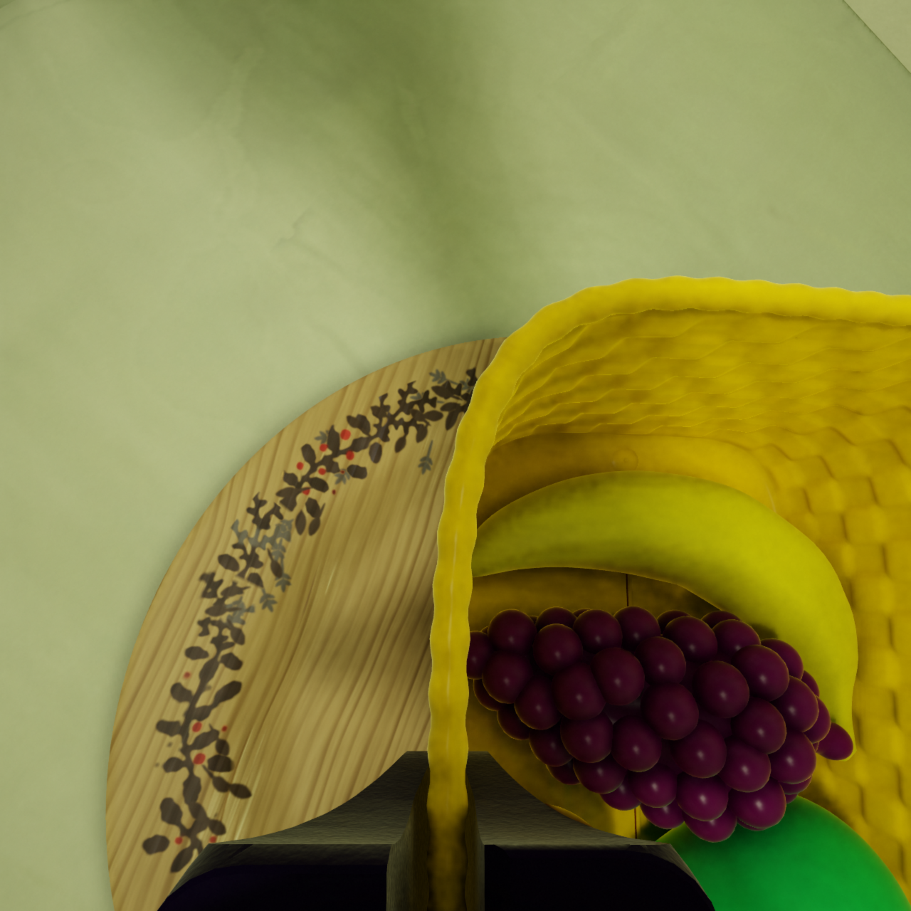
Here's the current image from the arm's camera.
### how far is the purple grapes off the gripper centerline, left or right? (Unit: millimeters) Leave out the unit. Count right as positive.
63

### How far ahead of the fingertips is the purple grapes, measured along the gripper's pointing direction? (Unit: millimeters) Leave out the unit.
23

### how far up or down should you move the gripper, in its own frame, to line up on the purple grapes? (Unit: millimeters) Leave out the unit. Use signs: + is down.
-7

